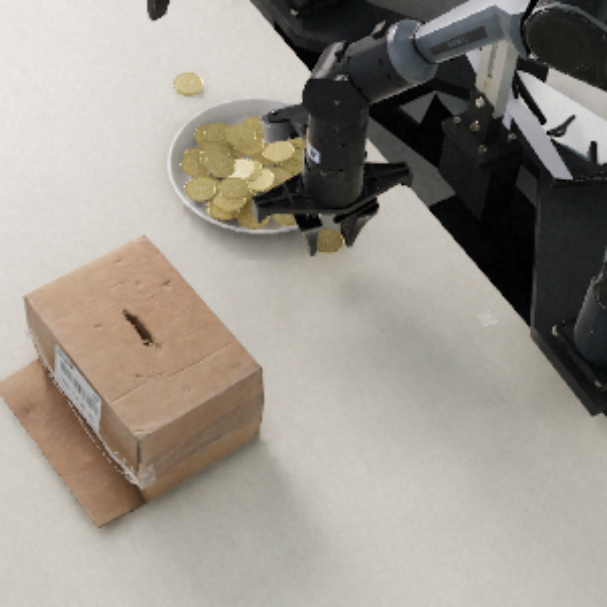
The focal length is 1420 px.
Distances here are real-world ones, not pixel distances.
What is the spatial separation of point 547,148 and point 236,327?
40.2 cm

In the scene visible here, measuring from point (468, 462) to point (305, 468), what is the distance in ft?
0.515

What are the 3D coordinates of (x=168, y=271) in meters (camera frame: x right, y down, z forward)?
(-0.128, -0.031, 1.349)

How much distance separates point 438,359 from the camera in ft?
4.705

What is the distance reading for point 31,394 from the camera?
1379 millimetres

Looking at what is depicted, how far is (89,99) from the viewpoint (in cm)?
162.3

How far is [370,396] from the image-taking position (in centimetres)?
140.4

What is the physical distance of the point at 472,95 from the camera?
1549 mm

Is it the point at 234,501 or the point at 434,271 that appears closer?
the point at 234,501

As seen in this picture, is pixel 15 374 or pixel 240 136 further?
pixel 240 136

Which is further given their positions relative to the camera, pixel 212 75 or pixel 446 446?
pixel 212 75

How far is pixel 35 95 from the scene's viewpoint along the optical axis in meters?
1.622

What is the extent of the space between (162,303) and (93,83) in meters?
0.418

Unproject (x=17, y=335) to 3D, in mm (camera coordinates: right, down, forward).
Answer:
(-286, 32, 1423)

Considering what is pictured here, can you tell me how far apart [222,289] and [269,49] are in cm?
36.4

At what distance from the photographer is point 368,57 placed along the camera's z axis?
1235 millimetres

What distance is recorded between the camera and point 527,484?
1354 millimetres
